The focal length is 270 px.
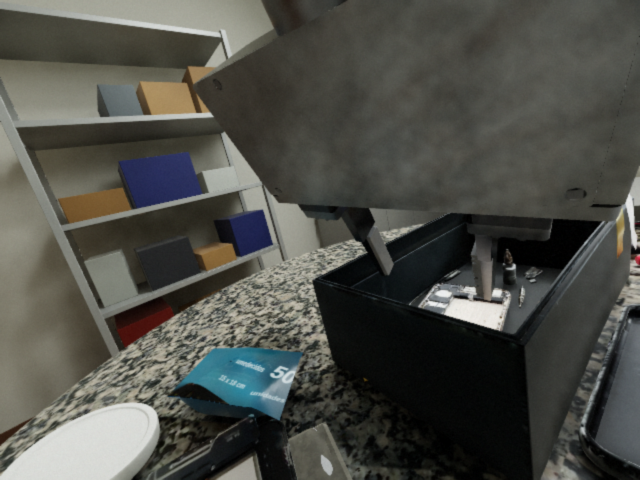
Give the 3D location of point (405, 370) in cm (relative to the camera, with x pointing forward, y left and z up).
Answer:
(15.2, -4.8, -7.3)

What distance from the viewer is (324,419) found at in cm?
17.2

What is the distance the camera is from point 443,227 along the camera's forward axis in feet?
0.98

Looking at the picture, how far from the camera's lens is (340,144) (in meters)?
0.10

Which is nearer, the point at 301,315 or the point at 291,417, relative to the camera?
the point at 291,417

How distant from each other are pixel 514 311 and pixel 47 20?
1.84 m

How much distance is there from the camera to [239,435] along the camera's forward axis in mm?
158

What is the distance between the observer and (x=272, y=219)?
5.778ft

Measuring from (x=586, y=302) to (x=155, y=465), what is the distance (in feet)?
0.90

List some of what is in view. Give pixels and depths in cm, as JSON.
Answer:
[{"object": "blue packet", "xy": [245, 383], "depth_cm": 18.4}]

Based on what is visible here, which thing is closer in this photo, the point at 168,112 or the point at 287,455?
the point at 287,455

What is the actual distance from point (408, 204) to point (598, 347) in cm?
17.9

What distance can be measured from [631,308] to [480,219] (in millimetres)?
190

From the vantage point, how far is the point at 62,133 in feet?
4.00

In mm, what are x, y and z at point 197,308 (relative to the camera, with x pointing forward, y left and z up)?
(409, 185, -104)

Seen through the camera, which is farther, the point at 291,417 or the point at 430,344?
the point at 291,417

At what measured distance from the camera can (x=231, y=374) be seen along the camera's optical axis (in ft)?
0.63

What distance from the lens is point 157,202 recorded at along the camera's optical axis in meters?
1.39
